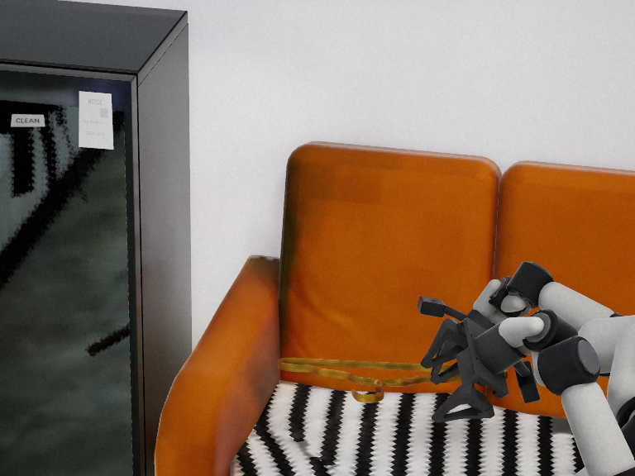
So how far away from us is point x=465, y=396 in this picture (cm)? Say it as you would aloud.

Two hundred ninety centimetres

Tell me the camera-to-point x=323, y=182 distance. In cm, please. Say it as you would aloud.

Four hundred twenty-three centimetres

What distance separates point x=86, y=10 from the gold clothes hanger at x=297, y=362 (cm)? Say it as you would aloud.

Eighty centimetres

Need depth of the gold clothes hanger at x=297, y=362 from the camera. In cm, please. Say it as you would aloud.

Three hundred ninety-eight centimetres

